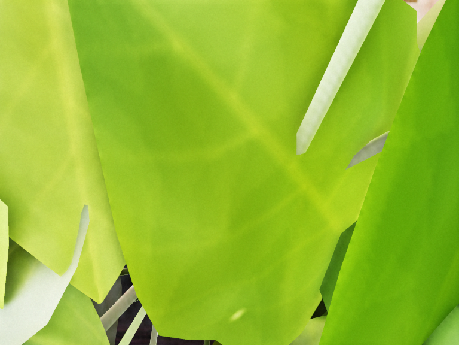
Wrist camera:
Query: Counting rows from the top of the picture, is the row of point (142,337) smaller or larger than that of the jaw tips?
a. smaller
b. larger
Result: b
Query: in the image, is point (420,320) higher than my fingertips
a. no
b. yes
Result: a
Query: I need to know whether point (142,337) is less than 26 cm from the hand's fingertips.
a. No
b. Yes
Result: b
